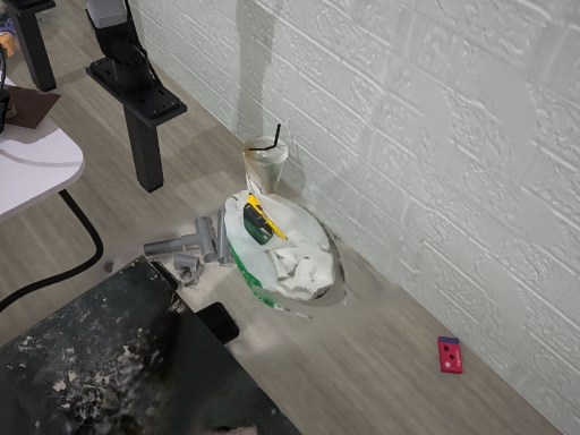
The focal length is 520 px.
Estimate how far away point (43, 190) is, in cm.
81.5
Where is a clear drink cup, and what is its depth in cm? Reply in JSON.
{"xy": [262, 181], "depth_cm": 111.2}
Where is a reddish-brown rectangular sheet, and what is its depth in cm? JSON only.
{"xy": [28, 107], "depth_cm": 93.0}
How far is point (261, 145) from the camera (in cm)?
109.9
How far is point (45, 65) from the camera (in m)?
1.305
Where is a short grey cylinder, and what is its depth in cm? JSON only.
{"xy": [185, 262], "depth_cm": 102.5}
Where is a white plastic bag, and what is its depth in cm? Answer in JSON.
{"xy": [309, 259], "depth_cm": 103.2}
